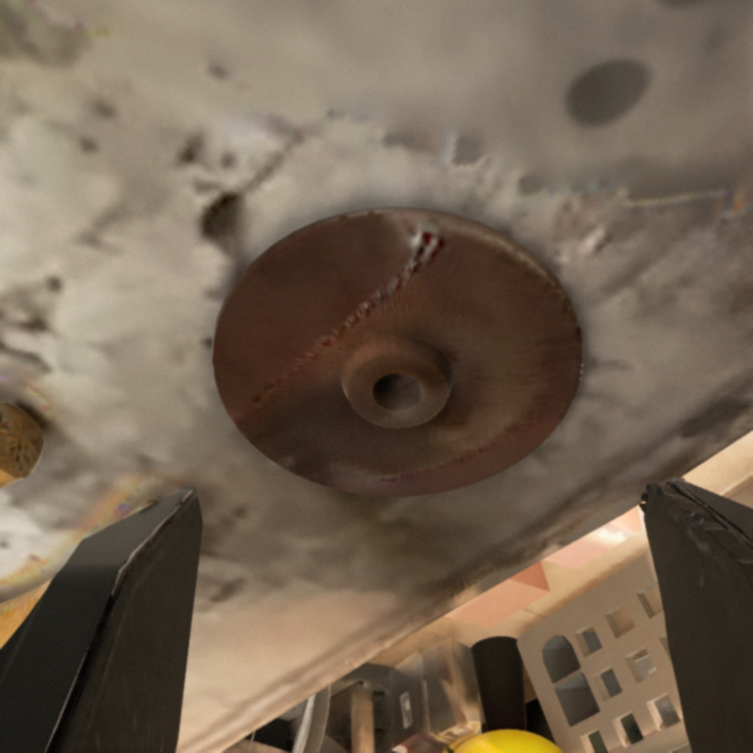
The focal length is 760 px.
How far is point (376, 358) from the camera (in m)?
0.12
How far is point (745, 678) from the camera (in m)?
0.07
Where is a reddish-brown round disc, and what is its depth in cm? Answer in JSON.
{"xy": [312, 350], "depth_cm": 11.9}
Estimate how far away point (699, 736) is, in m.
0.09
